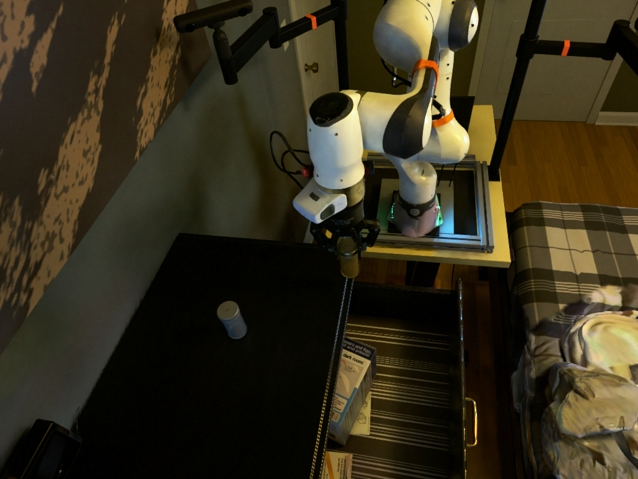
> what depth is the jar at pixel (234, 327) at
about 34.4 inches
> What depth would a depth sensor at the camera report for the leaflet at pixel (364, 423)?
about 37.7 inches
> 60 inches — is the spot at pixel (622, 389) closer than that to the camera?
yes
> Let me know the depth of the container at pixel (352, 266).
about 35.1 inches
